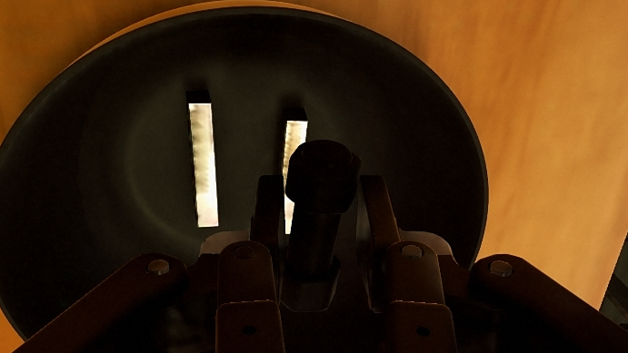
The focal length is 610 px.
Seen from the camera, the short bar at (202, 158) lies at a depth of 9.5 inches.
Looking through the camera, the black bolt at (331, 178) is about 6.4 inches away.
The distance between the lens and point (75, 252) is 9.6 inches.
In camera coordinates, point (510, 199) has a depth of 12.1 inches.
